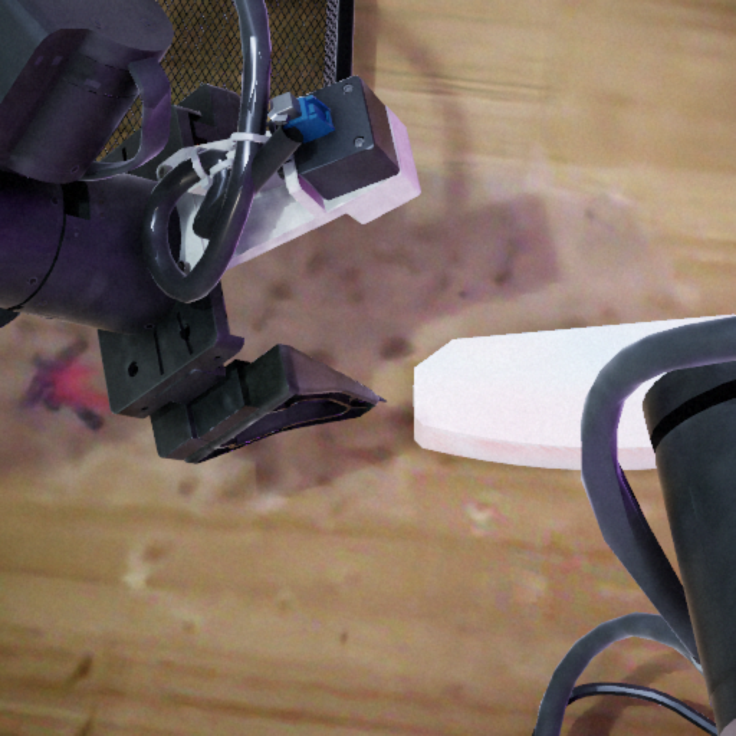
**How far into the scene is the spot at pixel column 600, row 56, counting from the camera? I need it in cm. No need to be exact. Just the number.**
115

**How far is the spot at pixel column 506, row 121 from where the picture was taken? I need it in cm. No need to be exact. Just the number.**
114

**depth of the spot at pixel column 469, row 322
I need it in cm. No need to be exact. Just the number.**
109

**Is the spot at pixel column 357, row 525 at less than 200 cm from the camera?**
Yes

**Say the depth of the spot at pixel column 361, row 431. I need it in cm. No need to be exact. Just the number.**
107

